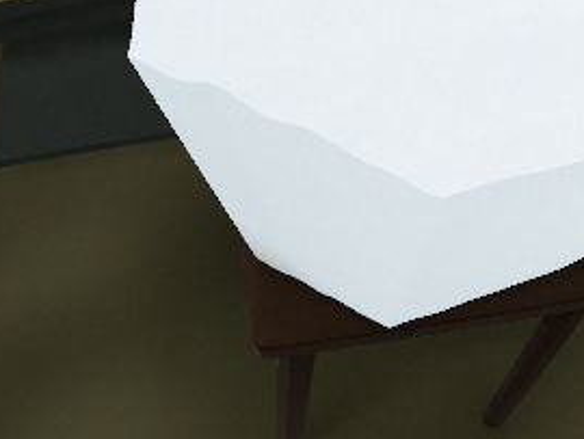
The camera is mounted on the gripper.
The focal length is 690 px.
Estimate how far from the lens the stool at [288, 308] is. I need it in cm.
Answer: approximately 39.2 cm
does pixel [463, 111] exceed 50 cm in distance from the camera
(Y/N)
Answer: N
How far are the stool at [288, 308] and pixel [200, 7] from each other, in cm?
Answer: approximately 20.6 cm
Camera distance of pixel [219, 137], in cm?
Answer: approximately 24.8 cm
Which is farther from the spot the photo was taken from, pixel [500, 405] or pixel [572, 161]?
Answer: pixel [500, 405]
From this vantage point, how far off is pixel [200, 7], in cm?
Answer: approximately 23.0 cm
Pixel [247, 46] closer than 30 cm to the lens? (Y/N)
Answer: Y
